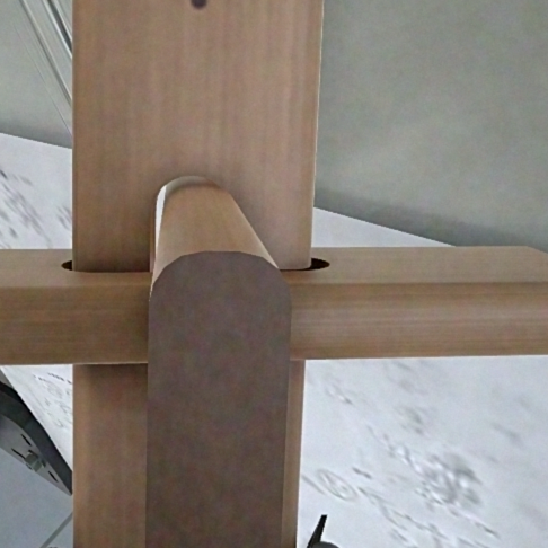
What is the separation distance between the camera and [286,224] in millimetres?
85

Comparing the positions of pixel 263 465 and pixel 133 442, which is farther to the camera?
pixel 133 442

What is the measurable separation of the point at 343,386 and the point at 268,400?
0.14 meters

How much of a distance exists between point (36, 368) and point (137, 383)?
0.26 m

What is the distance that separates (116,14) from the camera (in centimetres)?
7.8

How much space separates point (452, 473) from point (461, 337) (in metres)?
0.10

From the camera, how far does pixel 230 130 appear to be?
0.269ft

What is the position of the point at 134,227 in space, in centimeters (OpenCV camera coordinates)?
(-1.6, -0.5, 8.3)

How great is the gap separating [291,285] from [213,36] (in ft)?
0.09

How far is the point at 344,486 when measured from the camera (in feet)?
0.72

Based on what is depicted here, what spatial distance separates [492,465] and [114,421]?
4.03 inches

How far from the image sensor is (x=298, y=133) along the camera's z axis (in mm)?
83

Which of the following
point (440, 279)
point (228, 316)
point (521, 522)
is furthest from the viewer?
point (521, 522)

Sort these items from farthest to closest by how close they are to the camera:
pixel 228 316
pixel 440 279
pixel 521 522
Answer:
pixel 521 522 > pixel 440 279 > pixel 228 316

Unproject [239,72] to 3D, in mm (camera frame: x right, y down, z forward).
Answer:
(-4, -22, 81)

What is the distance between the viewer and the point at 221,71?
8.1cm

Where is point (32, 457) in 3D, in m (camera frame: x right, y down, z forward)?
(-0.131, 0.099, 0.407)

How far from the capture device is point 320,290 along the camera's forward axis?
0.08 metres

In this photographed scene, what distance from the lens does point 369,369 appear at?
16.7 cm

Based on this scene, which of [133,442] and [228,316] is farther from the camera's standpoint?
[133,442]

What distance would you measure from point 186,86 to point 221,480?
0.156 ft

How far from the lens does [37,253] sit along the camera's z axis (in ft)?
0.31
